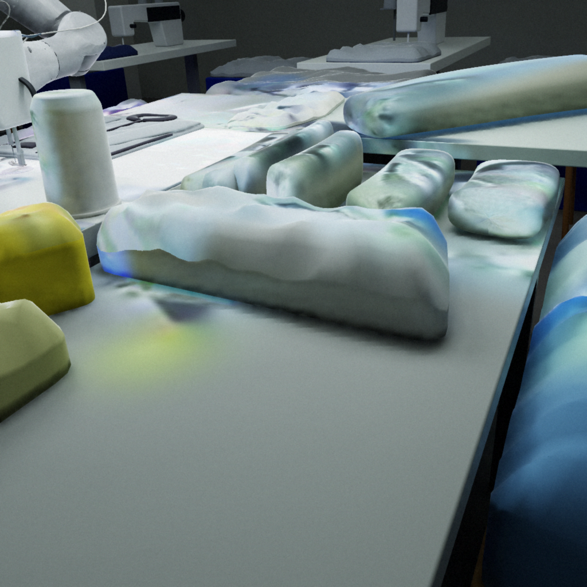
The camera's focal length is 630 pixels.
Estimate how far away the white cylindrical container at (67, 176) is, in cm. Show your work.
True span ≈ 16.4 cm
Opposite edges: (60, 89), (87, 218)
Apparent span = √((87 − 60)² + (218 − 89)²) = 132 px
Distance = focal length × true span / apparent span = 630 × 16.4 / 132 = 78.3 cm
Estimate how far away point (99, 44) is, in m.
1.393
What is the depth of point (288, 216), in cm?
72.5
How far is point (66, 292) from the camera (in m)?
0.692
